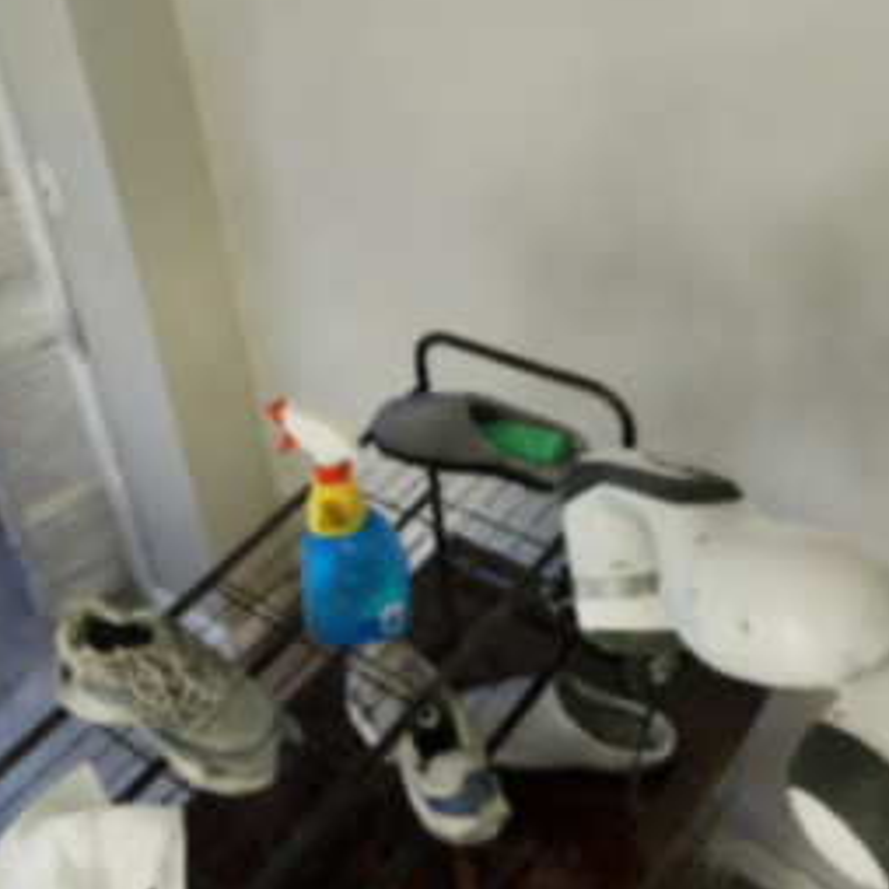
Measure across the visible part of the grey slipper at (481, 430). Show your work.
Actual span ≈ 9.3 cm
Edge pixels: (472, 475), (489, 396)
Apparent span = √((489 - 472)² + (475 - 396)²) = 81 px
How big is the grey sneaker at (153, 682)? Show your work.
Actual span ≈ 25.2 cm
Edge pixels: (59, 628), (294, 762)
Apparent span = √((294 - 59)² + (762 - 628)²) = 271 px
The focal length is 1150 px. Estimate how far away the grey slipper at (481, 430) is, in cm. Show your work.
Distance from the camera = focal length · actual span / apparent span = 1150 · 9.3 / 81 = 132.0 cm
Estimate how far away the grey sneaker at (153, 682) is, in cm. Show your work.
Distance from the camera = focal length · actual span / apparent span = 1150 · 25.2 / 271 = 106.9 cm
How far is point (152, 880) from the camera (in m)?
0.934
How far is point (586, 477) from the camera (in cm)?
102.5
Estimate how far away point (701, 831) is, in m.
1.411
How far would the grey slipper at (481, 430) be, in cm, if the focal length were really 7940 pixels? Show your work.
Distance from the camera = focal length · actual span / apparent span = 7940 · 9.3 / 81 = 911.6 cm
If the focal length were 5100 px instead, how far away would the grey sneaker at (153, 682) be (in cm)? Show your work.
Distance from the camera = focal length · actual span / apparent span = 5100 · 25.2 / 271 = 474.2 cm
